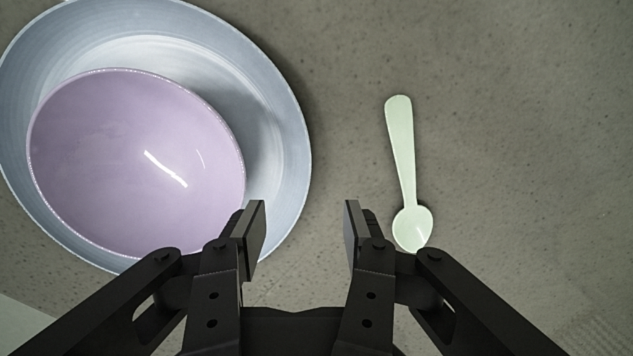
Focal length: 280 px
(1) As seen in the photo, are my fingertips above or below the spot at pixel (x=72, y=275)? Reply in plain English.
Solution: The fingertips appear above the spot at pixel (x=72, y=275) in the photo.
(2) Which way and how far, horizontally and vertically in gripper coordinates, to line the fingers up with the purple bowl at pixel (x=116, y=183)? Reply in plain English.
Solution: To center the purple bowl at pixel (x=116, y=183) on the tool axis, the gripper moves 153 mm left and 14 mm down.
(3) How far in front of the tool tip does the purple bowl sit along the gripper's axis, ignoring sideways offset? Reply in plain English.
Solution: 81 mm forward.
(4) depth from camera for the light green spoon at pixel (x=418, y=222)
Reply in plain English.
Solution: Maybe 284 mm.
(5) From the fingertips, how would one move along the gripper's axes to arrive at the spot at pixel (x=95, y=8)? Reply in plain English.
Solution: Move the gripper 141 mm left, 109 mm up and 91 mm forward.
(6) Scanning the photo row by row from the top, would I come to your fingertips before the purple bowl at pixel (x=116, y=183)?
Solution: No.
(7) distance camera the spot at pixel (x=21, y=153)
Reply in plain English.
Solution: Roughly 220 mm from the viewpoint.
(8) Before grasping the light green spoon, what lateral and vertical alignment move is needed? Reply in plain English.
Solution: 110 mm right and 73 mm down to line up with the light green spoon.
